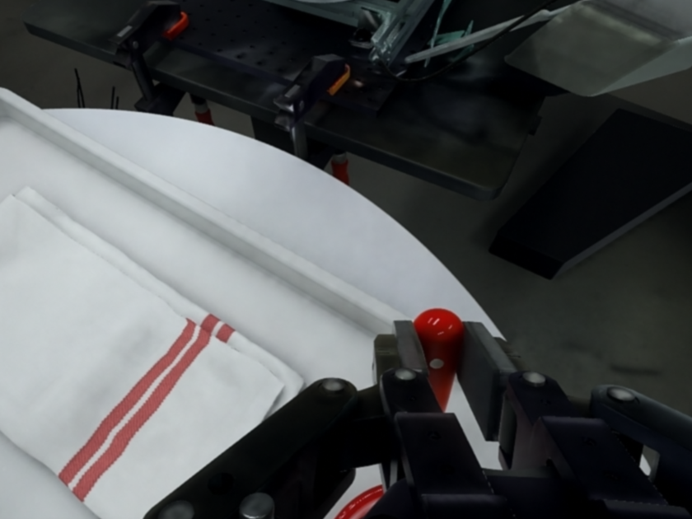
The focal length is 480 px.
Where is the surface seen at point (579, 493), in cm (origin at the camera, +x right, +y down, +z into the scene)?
(3.8, 3.9, 8.1)

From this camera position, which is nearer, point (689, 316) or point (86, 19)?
point (86, 19)

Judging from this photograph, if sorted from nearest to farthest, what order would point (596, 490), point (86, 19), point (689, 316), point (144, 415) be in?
point (596, 490), point (144, 415), point (86, 19), point (689, 316)

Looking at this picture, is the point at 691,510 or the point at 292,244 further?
the point at 292,244

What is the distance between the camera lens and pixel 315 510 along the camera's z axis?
105 millimetres

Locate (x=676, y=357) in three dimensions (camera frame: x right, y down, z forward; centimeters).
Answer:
(75.3, 22.3, 112.7)

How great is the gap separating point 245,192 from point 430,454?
0.373 m

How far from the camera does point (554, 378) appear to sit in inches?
43.18

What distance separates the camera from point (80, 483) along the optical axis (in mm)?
287

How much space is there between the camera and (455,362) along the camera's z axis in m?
0.165

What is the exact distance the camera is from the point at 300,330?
0.356m

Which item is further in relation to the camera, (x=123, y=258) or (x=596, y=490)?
(x=123, y=258)

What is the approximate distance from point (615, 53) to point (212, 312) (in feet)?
1.318

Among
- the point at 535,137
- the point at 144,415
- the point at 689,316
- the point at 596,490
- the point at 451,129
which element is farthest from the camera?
the point at 535,137

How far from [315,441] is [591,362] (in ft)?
3.876

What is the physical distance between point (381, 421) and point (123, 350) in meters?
0.273

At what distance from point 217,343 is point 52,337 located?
11.9 centimetres

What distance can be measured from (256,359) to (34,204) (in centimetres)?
23.5

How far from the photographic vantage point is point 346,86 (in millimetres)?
478

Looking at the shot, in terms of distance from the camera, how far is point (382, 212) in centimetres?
41.9

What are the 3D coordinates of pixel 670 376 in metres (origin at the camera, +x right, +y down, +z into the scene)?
(0.723, 0.260, 1.104)

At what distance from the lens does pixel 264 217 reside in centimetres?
41.6

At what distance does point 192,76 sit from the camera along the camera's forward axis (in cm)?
50.0
